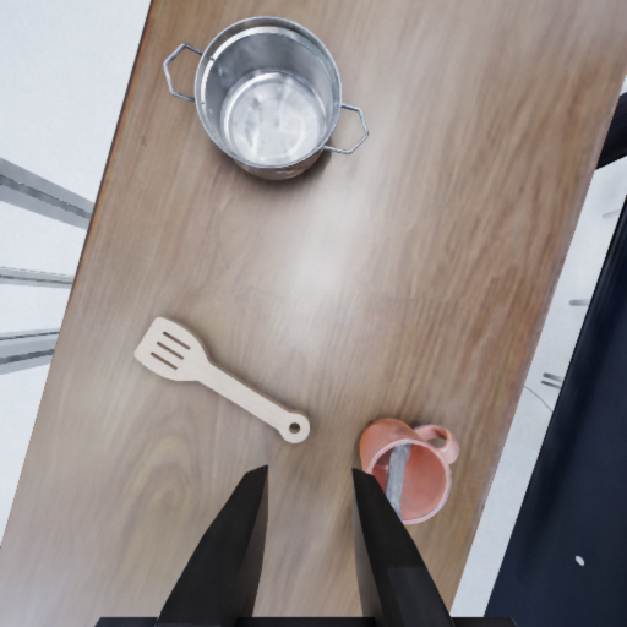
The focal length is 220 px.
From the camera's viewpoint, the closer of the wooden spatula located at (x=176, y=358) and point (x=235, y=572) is point (x=235, y=572).
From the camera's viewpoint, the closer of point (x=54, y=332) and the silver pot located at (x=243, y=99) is the silver pot located at (x=243, y=99).
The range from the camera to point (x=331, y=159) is 18.0 centimeters.
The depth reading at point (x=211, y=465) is 18.6 centimeters.
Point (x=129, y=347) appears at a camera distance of 18.0 centimeters.
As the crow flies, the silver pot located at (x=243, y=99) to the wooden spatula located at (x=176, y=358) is 21.4 centimeters.
